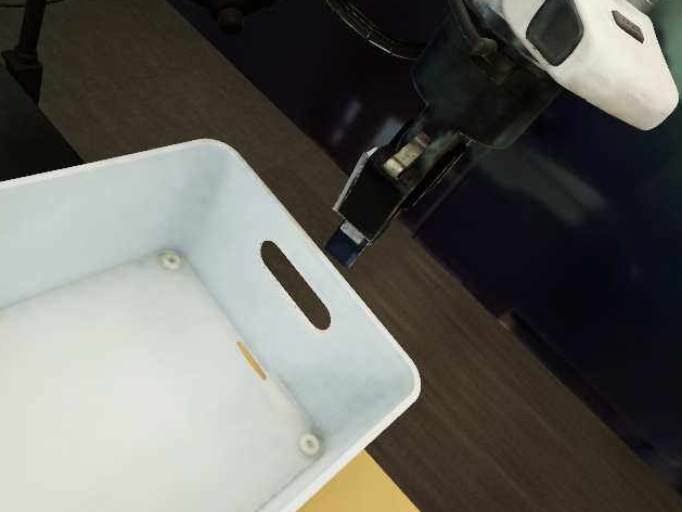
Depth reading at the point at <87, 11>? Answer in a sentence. From the lens, the point at <87, 11> is about 198 centimetres away.
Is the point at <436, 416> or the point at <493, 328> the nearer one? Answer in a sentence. Between the point at <436, 416> and the point at <493, 328>, the lens is nearest to the point at <436, 416>.
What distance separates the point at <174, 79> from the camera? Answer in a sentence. The camera sees the point at <174, 79> at a depth of 199 centimetres.
